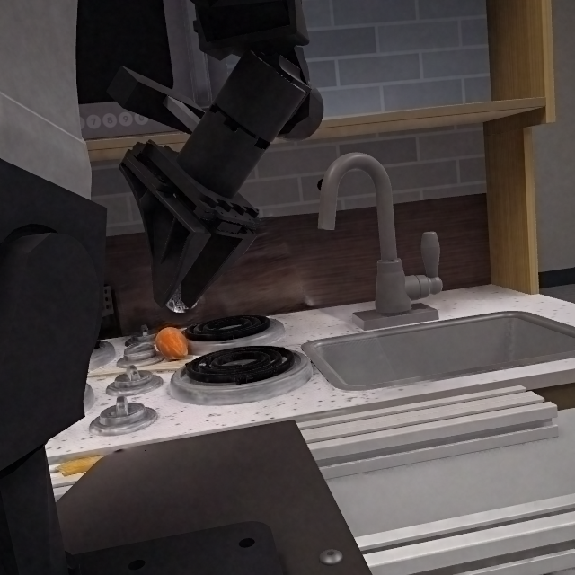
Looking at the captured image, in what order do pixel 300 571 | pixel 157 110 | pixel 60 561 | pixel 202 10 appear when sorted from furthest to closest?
pixel 157 110, pixel 202 10, pixel 300 571, pixel 60 561

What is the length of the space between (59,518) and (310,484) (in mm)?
118

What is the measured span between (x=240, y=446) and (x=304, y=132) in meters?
0.313

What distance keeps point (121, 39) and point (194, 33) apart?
8.1 cm

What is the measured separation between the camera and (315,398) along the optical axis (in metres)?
0.501

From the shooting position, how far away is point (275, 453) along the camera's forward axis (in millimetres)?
329

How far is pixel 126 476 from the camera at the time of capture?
1.054 ft

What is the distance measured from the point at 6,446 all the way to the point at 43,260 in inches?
2.03

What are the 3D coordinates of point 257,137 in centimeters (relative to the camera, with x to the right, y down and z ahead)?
(-2.4, -12.0, 48.9)

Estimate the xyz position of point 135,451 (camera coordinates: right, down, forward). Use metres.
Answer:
(-0.088, 0.095, 0.353)

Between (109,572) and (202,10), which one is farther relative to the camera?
(202,10)

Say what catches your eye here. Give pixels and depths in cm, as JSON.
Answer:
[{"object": "stove knob", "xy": [127, 412], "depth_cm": 47.9}, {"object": "orange vegetable", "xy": [165, 344], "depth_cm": 65.8}, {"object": "tap lever", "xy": [432, 249], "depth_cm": 72.1}, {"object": "tap spout", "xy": [325, 198], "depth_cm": 66.7}]

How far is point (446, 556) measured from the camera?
0.235 metres

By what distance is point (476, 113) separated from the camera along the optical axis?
704 mm

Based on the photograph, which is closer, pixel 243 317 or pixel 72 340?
pixel 72 340

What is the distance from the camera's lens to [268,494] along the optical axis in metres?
0.286

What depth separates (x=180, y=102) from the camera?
0.528 metres

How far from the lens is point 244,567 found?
0.211 meters
